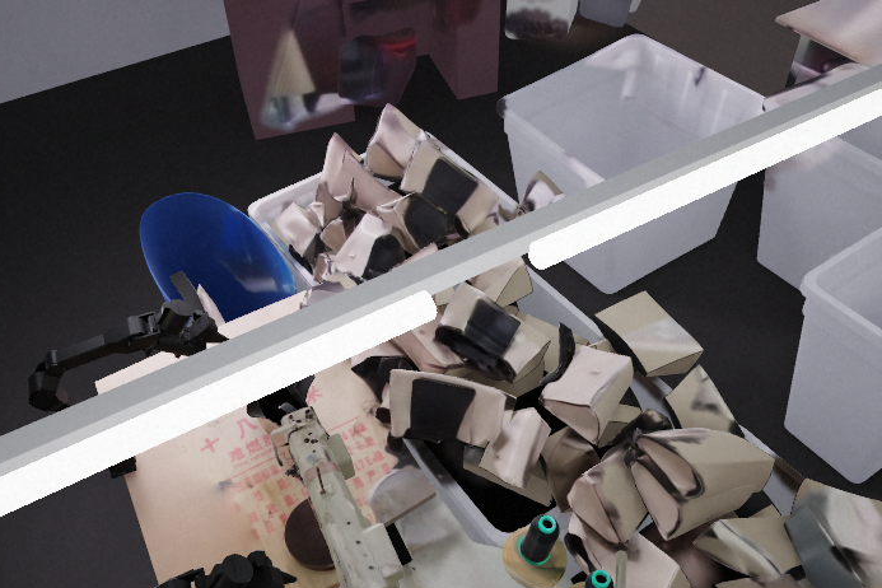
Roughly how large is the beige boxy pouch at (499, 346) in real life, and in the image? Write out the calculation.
Physical size ≈ 27.6 cm
Edges: (445, 309), (532, 370)
Size in pixels = √((532 − 445)² + (370 − 309)²) = 106 px
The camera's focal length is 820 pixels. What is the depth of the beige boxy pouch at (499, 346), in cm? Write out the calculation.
Distance = focal length × physical size / size in pixels = 820 × 27.6 / 106 = 213.5 cm
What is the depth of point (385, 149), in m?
2.642
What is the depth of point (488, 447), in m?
2.002
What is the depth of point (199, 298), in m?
2.702
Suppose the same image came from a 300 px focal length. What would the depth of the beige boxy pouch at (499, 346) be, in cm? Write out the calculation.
Distance = focal length × physical size / size in pixels = 300 × 27.6 / 106 = 78.1 cm
